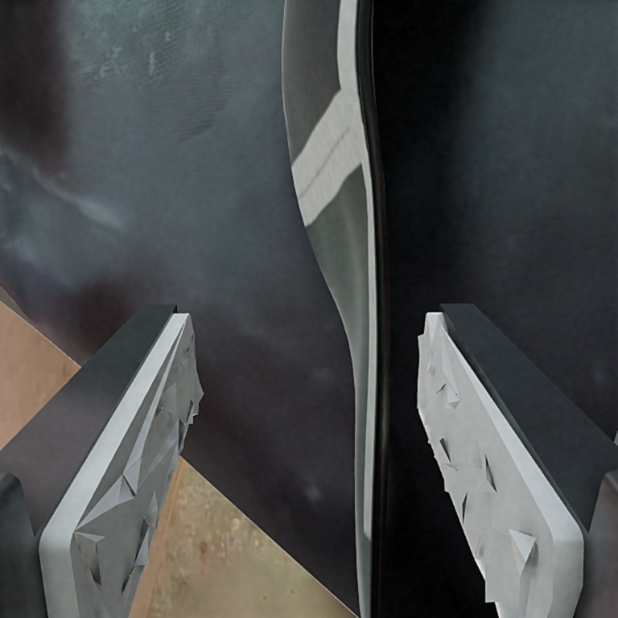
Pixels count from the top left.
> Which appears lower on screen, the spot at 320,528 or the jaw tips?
The spot at 320,528
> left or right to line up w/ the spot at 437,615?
Right
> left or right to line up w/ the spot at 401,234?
Right
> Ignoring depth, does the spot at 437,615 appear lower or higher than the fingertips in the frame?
Lower
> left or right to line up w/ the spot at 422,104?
Right
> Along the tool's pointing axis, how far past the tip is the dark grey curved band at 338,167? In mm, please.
About 53 mm
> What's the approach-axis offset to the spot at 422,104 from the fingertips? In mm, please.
About 81 mm
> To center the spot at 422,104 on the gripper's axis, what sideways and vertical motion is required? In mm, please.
Right by 29 mm, up by 31 mm
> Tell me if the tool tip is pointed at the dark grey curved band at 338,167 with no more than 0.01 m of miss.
No
